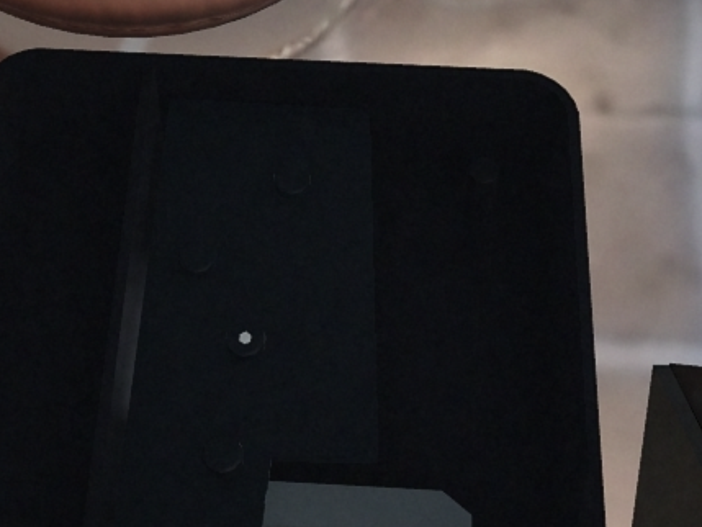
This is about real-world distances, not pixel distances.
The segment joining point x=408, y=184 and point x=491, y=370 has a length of 22mm.
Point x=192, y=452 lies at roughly 117mm from the camera.
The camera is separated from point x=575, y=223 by 123mm.
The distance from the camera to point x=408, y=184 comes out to 141mm.
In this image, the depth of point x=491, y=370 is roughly 132mm.
